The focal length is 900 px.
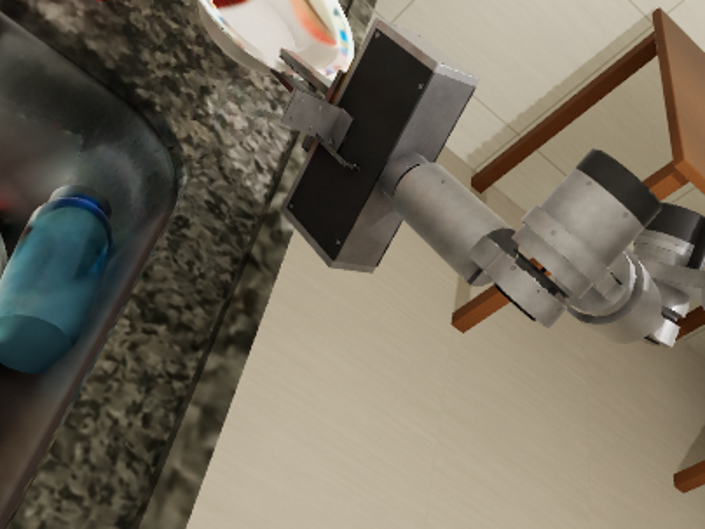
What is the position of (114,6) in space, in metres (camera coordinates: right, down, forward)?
(-0.194, -0.211, 0.746)

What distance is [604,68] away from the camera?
2.517 meters

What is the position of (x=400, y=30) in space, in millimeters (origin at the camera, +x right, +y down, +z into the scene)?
(33, -162, 619)

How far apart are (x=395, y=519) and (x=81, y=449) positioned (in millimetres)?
1422

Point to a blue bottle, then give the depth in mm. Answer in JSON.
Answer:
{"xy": [65, 297], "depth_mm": 630}

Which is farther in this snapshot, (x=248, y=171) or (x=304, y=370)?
(x=304, y=370)

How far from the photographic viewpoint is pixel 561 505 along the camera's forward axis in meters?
2.235

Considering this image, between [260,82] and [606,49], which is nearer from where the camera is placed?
[260,82]

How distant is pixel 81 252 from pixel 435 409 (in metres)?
1.549

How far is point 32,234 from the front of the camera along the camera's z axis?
0.669m

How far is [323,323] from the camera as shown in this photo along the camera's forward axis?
203.3 cm

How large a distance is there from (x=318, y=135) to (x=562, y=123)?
6.688 feet

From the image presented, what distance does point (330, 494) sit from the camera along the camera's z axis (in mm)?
1794

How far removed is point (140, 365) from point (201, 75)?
29.2 centimetres

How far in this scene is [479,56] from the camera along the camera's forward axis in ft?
8.423

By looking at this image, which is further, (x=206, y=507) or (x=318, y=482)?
(x=318, y=482)

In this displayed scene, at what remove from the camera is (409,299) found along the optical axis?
227.6 cm

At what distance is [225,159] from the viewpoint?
2.414 feet
